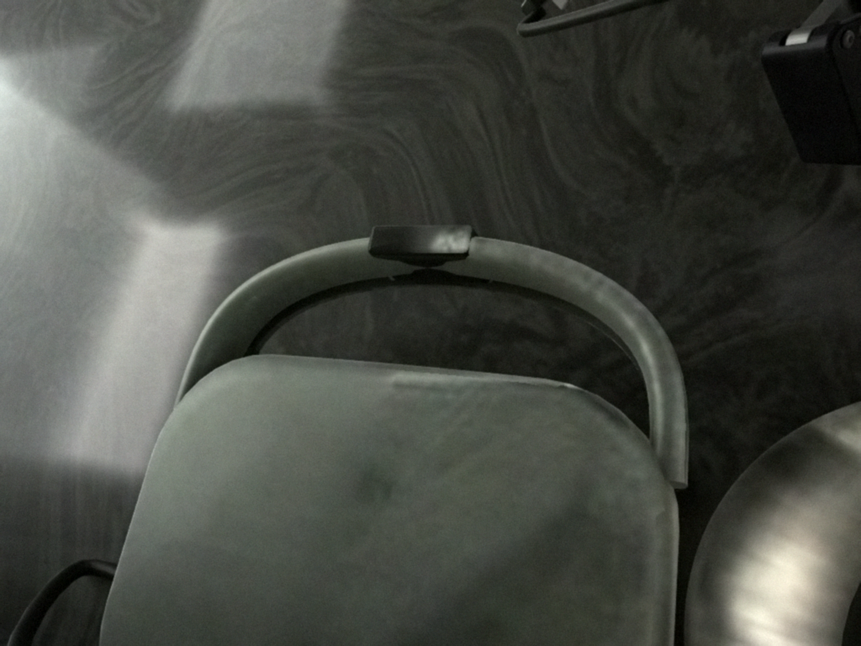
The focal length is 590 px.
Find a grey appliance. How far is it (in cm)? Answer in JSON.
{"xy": [392, 466], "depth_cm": 21.4}
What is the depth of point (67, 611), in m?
0.36
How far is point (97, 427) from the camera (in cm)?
40.3
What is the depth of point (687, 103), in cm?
33.3
